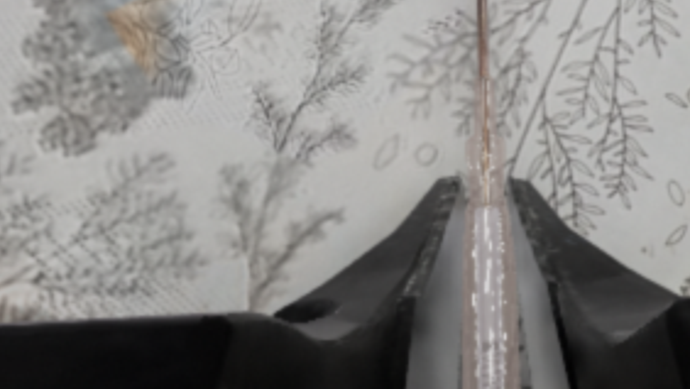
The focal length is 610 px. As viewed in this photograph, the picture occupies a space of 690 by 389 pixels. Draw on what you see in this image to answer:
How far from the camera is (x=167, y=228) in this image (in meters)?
0.191

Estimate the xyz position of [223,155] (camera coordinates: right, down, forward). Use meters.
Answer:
(-0.032, -0.012, 0.191)

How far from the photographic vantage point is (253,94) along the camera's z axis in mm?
192

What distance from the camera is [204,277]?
186 millimetres

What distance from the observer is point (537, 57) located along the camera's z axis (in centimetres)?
17.2

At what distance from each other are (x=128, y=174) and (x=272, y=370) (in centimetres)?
16.6

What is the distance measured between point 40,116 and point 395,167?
10.6 centimetres

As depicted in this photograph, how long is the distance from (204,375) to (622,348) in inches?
1.16

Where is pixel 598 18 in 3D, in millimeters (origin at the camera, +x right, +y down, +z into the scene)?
(76, -54, 169)

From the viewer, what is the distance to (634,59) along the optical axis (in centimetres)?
16.5

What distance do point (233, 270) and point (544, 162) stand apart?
0.092 metres

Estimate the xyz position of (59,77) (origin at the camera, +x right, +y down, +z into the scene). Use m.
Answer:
(-0.081, -0.036, 0.208)

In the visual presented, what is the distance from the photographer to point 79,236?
19.7 centimetres

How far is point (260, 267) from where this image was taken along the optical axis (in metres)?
0.182

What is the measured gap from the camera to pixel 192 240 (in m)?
0.189

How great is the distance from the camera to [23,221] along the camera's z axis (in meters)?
0.202
